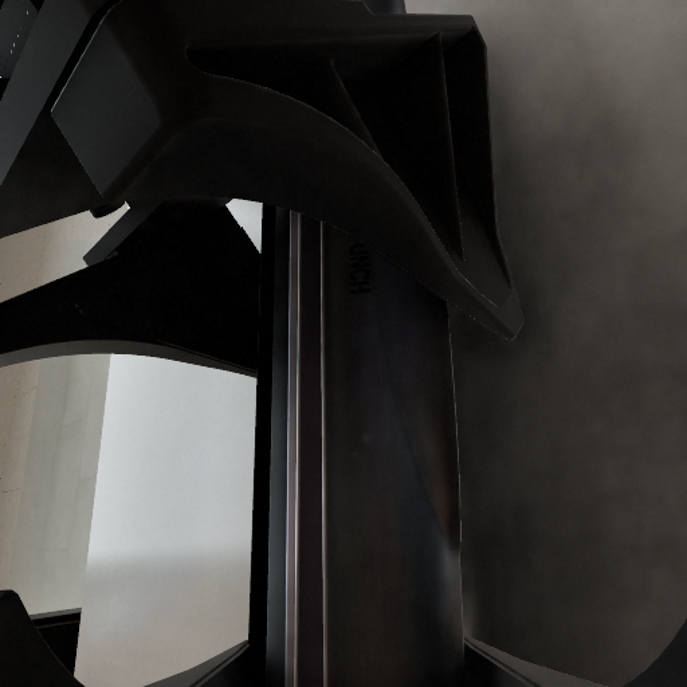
[INFO] proximity winner the point at (642, 494) vs the point at (623, 55): the point at (642, 494)
[INFO] estimated depth of the point at (256, 452): 6.0in
[INFO] the point at (552, 556) depth (from camera): 5.4in
[INFO] the point at (517, 145) camera distance: 6.8in
[INFO] point-to-point distance the point at (256, 452)–the point at (552, 556): 3.4in
[INFO] distance from camera to the point at (538, 15): 7.0in
[INFO] the point at (517, 145) distance from the point at (486, 388): 3.3in
[INFO] depth to the point at (486, 388): 6.3in
